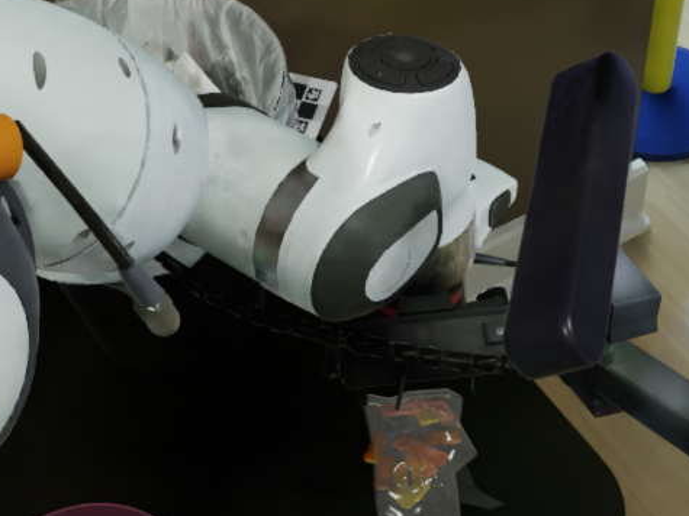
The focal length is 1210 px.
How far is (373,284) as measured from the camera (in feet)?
2.349

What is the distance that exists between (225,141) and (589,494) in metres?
0.473

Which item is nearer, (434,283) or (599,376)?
(599,376)

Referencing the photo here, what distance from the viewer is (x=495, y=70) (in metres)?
1.769

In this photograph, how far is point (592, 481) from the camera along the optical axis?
1020 mm

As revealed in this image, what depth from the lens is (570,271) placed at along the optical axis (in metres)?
0.488

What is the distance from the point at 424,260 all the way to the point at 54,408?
49.9cm

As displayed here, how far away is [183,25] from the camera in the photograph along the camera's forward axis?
105.7cm

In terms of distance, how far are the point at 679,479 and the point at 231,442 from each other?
99.1cm

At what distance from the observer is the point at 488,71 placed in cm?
176.3

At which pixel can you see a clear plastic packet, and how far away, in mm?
[438,480], 1010 mm

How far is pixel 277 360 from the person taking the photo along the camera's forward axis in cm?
112.9

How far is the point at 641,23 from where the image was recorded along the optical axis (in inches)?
73.72

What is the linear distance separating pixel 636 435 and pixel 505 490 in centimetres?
93.3

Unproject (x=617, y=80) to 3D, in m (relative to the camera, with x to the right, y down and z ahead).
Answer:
(0.126, -0.082, 0.563)

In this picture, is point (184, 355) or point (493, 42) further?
point (493, 42)

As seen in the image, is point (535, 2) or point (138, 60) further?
point (535, 2)

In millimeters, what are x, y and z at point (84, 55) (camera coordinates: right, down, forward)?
(-100, -78, 467)
